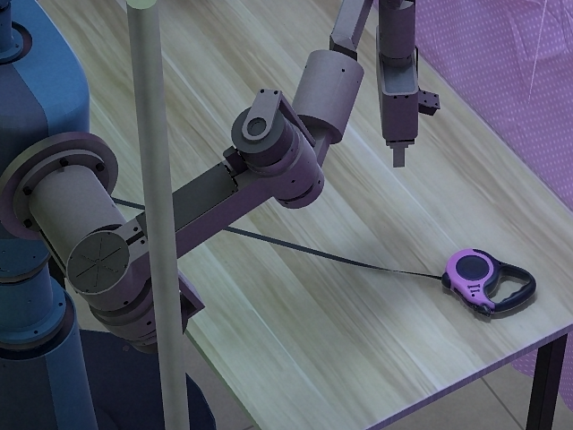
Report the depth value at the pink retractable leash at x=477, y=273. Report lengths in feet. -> 9.0ft.
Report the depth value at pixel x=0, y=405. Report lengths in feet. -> 9.5ft.
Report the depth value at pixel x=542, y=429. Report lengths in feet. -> 9.9ft.
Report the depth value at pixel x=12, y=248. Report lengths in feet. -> 8.6ft.
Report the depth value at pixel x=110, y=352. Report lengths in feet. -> 10.7ft.
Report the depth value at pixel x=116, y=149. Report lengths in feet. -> 9.7ft.
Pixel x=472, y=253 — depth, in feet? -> 9.1ft.
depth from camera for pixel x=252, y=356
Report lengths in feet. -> 8.8ft.
